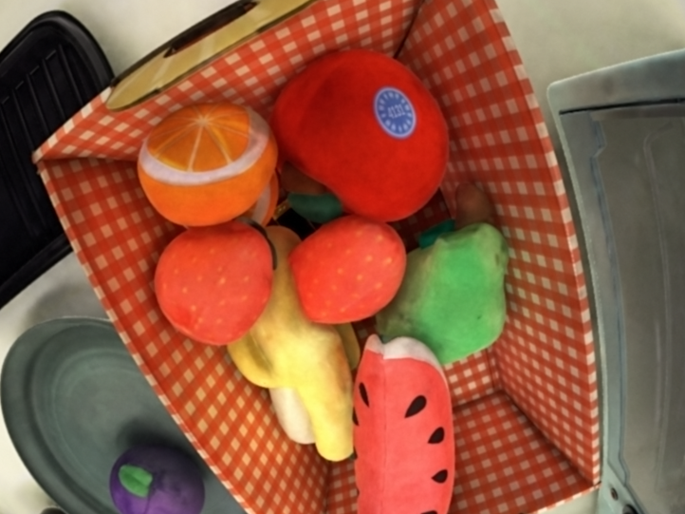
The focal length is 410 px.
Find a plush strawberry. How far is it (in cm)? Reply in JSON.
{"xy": [338, 268], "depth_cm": 16.4}
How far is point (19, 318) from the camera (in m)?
0.254
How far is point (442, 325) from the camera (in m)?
0.176
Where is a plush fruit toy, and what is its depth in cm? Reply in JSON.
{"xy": [361, 106], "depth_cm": 13.1}
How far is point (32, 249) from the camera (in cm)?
23.2
